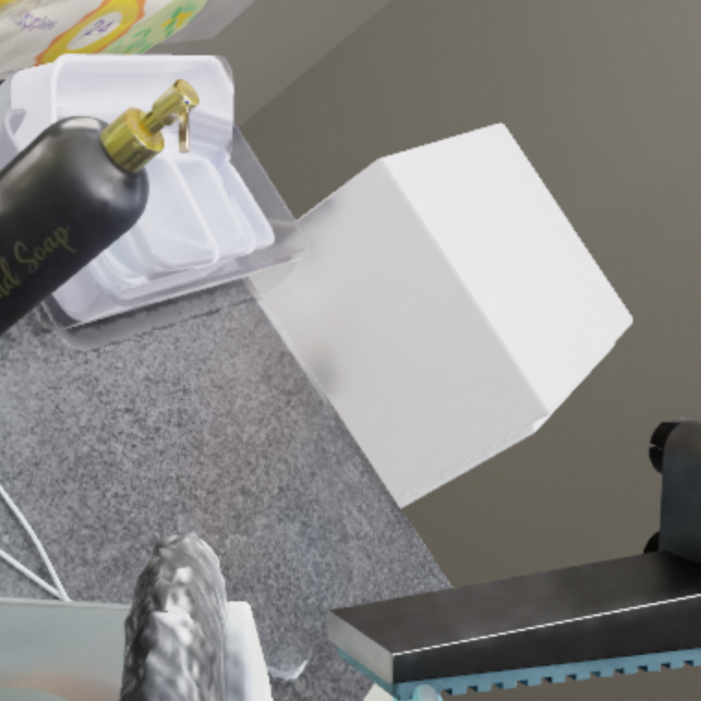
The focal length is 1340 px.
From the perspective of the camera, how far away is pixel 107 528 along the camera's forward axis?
0.79m

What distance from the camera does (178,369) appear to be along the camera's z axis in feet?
3.10

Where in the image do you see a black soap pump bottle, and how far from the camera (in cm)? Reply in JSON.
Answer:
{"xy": [19, 238], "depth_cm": 69.8}

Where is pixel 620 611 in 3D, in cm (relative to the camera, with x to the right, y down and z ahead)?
(4.1, 4.0, 20.9)

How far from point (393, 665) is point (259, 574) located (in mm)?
710

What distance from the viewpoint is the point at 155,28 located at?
1.05m

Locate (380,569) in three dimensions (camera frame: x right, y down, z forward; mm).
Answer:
(23, 167, 1022)

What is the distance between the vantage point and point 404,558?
1.06 meters

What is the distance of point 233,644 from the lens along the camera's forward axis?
0.628 ft

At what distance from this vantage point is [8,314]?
2.416 feet

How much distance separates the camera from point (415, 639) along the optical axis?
199 millimetres

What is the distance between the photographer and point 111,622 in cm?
38.6
